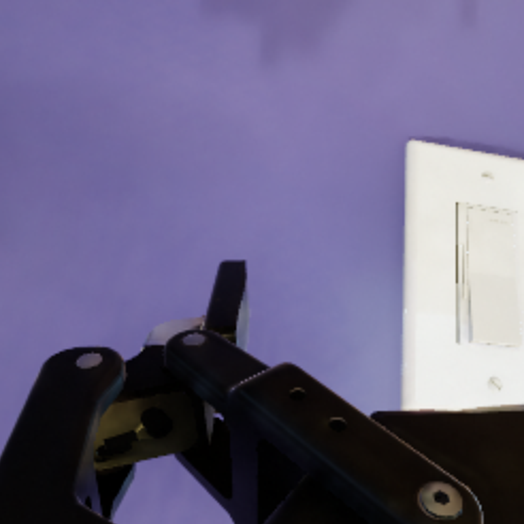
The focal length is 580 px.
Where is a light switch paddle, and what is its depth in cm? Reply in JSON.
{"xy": [495, 258], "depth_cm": 26.3}
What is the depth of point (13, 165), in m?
0.225
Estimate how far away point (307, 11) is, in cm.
28.5
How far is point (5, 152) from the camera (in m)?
0.226
